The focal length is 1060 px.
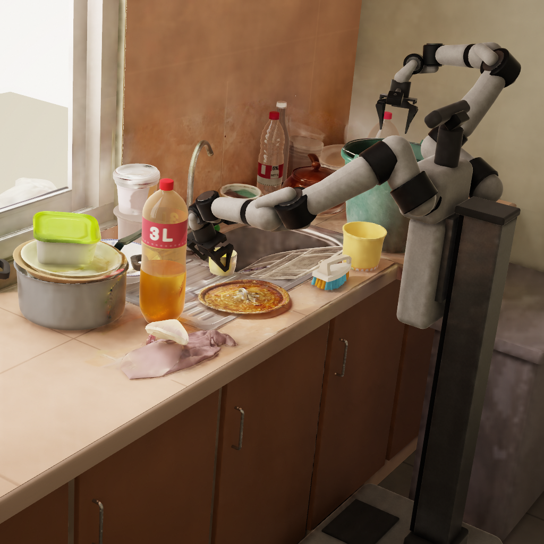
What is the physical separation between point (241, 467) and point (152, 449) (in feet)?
1.42

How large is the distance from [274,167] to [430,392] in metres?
0.86

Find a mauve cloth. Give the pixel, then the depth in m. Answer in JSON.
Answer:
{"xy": [171, 352], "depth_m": 2.384}

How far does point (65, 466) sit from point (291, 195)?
2.748 feet

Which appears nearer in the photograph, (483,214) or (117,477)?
(117,477)

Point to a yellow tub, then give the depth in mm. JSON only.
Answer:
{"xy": [363, 251], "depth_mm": 2919}

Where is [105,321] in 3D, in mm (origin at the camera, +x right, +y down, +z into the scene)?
(-391, 117, 2501)

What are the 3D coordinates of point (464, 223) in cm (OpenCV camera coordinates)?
(46.2, -11.5, 254.6)

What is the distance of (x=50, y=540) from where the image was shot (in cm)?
209.4

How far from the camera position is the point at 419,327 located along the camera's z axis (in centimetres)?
266.6

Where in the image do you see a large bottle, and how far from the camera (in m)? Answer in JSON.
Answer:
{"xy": [159, 305], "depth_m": 2.482}

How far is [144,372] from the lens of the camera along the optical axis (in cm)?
230.6

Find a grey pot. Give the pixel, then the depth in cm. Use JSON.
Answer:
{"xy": [74, 303], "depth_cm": 243.6}

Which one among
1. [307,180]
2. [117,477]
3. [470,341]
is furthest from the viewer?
[307,180]

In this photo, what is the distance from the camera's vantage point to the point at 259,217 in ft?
8.17

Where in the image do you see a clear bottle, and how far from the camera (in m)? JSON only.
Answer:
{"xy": [274, 144], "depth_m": 3.330}

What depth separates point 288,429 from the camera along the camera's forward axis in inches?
112.32

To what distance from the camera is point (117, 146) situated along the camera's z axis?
289.7 centimetres

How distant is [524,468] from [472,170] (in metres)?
1.11

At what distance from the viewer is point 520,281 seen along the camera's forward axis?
3.51 meters

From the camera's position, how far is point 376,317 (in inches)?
123.55

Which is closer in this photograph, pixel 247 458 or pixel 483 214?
pixel 483 214

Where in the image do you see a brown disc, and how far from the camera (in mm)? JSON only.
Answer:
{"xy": [272, 296], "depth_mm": 2733}
